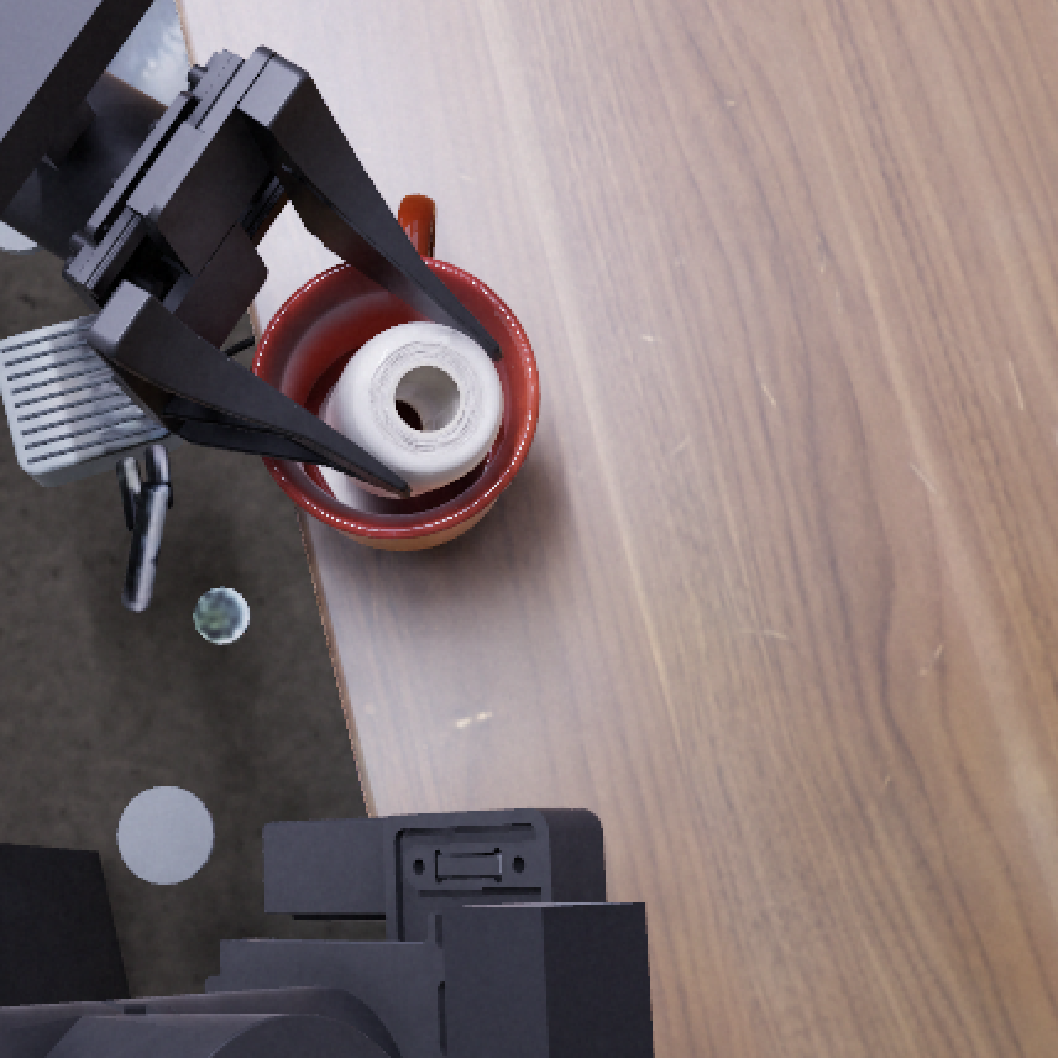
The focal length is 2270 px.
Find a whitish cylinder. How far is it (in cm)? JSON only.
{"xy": [463, 436], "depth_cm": 68.9}
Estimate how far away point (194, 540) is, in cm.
168.6
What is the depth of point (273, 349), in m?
0.738
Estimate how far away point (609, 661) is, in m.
0.785
